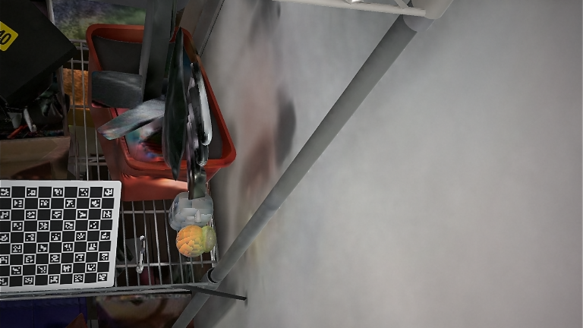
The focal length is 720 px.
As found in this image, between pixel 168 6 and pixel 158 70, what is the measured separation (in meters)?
0.10

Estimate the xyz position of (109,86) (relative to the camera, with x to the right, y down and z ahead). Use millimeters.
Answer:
(-298, -126, 1182)

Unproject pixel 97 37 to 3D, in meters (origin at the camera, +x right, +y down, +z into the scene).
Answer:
(-0.343, -0.224, 1.277)

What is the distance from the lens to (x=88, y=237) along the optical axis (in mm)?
1215

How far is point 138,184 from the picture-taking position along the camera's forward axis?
1.27m

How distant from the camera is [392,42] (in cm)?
74.0

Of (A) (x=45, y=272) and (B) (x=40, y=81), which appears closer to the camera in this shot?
(B) (x=40, y=81)

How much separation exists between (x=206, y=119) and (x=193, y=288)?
1.177 feet

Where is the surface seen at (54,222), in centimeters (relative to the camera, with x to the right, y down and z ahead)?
(-38.9, 9.7, 118.5)

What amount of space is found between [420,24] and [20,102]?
66.8cm

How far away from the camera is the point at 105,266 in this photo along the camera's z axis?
1245 mm

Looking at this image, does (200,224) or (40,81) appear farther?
(200,224)

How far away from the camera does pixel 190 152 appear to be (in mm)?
1153

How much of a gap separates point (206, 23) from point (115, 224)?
459 millimetres

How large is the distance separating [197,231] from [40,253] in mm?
265

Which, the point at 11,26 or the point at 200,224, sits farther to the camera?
the point at 200,224

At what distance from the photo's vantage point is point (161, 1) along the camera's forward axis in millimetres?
1136

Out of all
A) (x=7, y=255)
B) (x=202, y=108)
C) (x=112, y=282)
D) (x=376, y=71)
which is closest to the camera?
(x=376, y=71)

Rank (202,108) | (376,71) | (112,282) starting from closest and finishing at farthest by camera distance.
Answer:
1. (376,71)
2. (202,108)
3. (112,282)

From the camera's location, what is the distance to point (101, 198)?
1199mm

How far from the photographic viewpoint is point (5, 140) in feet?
3.63

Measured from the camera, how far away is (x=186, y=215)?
4.237ft

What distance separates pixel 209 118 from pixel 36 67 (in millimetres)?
274
